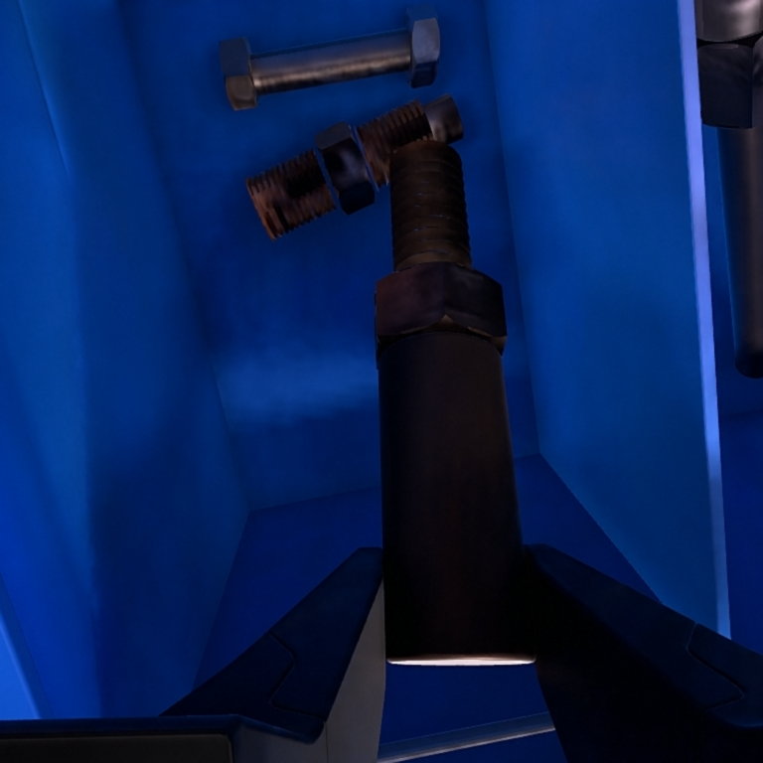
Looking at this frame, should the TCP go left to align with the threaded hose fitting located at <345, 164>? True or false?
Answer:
True.
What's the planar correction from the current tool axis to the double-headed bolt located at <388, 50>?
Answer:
Left 8 millimeters, up 105 millimeters.
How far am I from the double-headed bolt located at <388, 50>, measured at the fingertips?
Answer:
142 millimeters.
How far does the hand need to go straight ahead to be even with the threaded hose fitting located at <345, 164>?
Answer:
91 millimeters.
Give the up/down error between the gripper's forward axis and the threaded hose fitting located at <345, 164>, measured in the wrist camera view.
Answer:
Up 74 millimeters.
